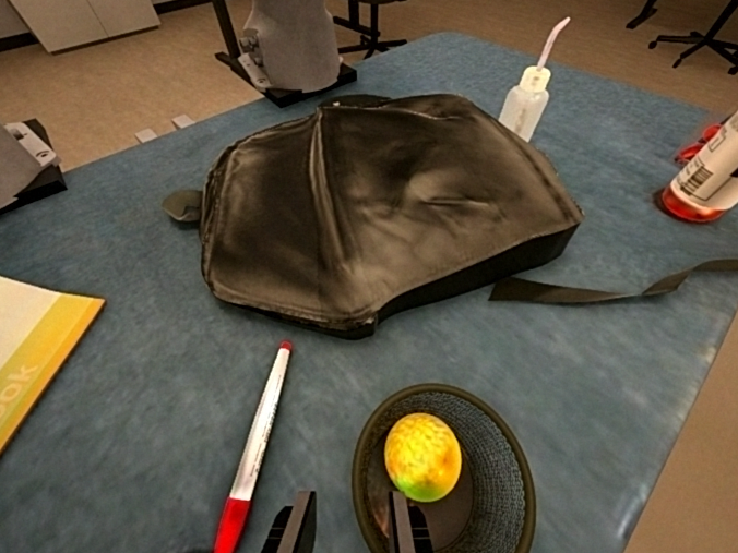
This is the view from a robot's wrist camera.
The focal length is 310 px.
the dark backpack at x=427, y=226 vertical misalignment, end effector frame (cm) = up 14.5
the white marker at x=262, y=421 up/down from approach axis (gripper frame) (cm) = down 1.4
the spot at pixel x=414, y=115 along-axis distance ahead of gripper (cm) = 25.0
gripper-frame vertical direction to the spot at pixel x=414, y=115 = up
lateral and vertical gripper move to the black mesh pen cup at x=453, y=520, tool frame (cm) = right 6.4 / down 6.9
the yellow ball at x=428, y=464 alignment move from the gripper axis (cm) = right 4.3 / down 1.6
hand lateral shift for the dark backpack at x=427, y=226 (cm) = right 6.2
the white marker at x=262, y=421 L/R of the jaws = left
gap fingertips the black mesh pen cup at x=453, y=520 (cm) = 12.8
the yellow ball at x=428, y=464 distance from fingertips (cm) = 7.8
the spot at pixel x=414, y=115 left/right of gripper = right
